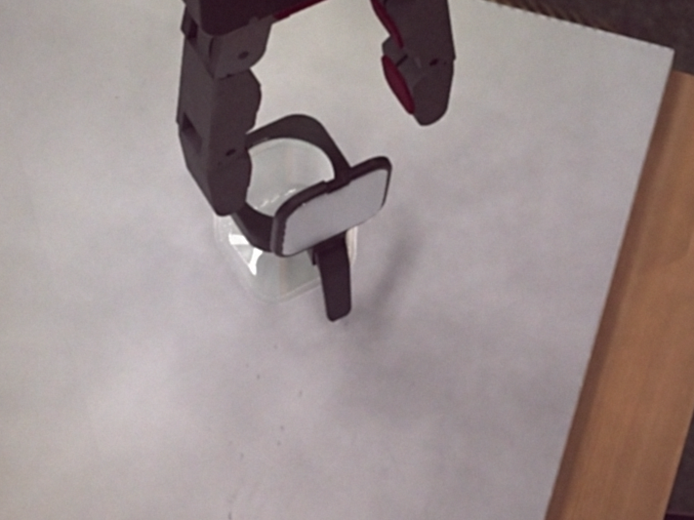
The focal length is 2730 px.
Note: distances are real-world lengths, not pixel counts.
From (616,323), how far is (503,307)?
72mm

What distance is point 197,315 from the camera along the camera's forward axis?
5.323 ft

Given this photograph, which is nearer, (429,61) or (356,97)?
(429,61)

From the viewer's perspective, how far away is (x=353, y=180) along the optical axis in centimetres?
149.4

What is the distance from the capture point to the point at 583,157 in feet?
5.527

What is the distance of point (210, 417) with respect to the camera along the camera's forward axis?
5.210 ft

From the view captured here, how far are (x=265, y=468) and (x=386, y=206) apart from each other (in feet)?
0.632

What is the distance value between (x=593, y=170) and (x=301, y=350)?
8.69 inches

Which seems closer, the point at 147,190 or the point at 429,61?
the point at 429,61

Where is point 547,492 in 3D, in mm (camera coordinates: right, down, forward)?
(115, 134, 1567)

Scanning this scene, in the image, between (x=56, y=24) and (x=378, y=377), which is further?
(x=56, y=24)

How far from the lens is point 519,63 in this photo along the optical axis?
172.0 cm

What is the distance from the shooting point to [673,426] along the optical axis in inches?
63.45

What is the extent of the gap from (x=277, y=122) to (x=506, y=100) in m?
0.178

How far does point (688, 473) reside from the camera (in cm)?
229.1

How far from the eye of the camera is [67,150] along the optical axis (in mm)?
1680

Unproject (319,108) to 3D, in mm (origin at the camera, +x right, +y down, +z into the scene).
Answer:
(-17, -94, 1700)

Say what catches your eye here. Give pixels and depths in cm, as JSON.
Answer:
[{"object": "clear jar", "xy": [291, 240], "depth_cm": 152.0}]
